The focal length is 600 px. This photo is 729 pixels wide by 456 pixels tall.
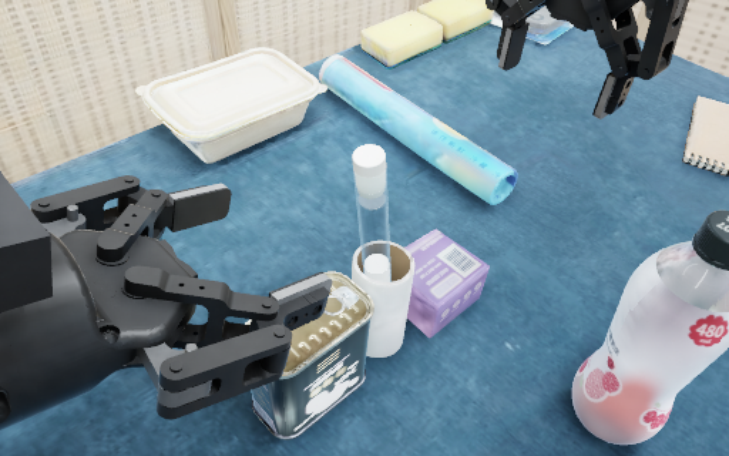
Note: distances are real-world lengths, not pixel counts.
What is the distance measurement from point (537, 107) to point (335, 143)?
0.28 meters

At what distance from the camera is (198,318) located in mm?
521

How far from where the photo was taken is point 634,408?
16.23 inches

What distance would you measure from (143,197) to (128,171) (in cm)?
36.3

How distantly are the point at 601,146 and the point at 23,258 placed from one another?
687 mm

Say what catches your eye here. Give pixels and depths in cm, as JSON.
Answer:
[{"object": "purple box", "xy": [433, 292], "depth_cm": 49.5}, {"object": "transparent tube", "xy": [370, 197], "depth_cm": 37.1}, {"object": "blue cling film roll", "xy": [370, 104], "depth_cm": 71.9}, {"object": "plastic bottle", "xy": [618, 408], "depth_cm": 41.9}, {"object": "lidded food container", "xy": [215, 154], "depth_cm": 65.9}]

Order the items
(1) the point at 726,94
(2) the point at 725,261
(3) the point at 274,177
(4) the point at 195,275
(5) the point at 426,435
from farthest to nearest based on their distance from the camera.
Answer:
(1) the point at 726,94, (3) the point at 274,177, (5) the point at 426,435, (2) the point at 725,261, (4) the point at 195,275

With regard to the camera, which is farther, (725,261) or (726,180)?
(726,180)

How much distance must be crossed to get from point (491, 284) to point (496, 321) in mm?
43

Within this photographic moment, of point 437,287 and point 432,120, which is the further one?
point 432,120

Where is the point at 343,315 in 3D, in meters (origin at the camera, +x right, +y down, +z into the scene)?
(-0.015, 0.062, 0.422)

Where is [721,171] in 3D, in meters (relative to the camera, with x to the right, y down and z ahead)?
(0.415, -0.065, 0.694)

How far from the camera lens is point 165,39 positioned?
1084 mm

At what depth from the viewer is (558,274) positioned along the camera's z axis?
0.58 m

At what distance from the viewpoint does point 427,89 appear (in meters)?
0.81

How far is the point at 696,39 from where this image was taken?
1.17 metres

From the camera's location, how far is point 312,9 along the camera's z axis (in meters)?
1.22

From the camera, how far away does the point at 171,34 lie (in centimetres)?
108.7
